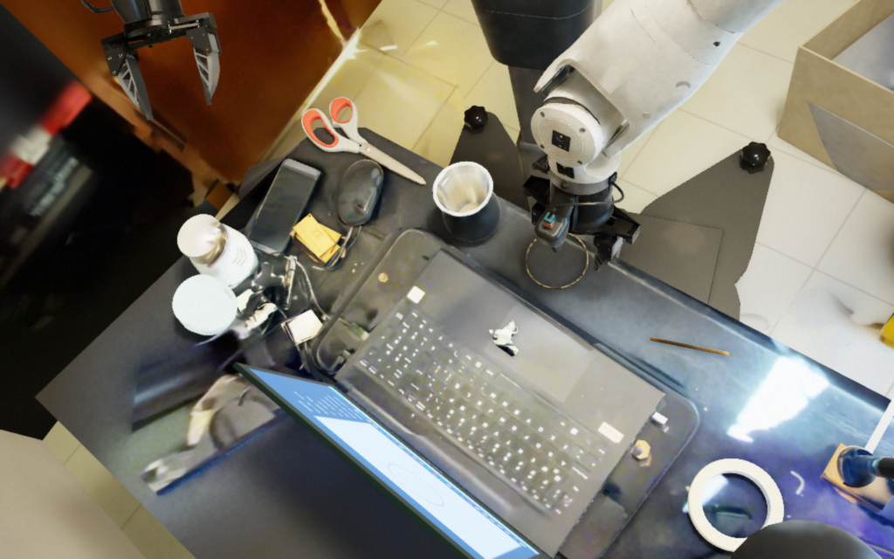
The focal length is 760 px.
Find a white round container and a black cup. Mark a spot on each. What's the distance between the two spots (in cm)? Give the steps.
White round container: at (213, 314), depth: about 108.0 cm
Black cup: at (477, 220), depth: about 104.0 cm
Gap across the image: about 39.6 cm
Depth gap = 108.0 - 104.0 = 4.0 cm
Straight-line distance = sqrt(gap across the image^2 + depth gap^2) = sqrt(39.6^2 + 4.0^2) = 39.8 cm
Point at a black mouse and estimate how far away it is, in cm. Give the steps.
Pixel: (354, 209)
Edge pixels: (347, 224), (369, 159)
Apparent size = sqrt((369 - 347)^2 + (224 - 159)^2) = 69 px
Actual size: about 10.7 cm
Depth = focal length * actual size / apparent size = 760 * 10.7 / 69 = 117.9 cm
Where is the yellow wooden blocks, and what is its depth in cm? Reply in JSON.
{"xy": [309, 225], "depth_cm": 115.5}
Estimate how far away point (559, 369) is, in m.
0.977
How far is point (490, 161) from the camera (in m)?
1.984
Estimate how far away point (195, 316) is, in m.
1.083
